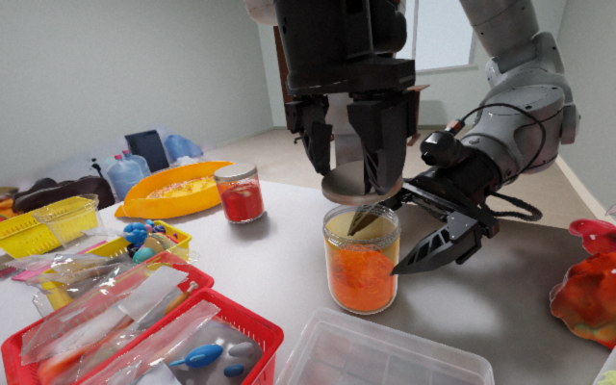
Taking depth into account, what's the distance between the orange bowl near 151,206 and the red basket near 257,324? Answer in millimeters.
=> ~448 mm
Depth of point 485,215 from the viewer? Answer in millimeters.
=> ~251 mm
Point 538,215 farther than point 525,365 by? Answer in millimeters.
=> ~47 mm
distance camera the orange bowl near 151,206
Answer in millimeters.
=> ~543 mm
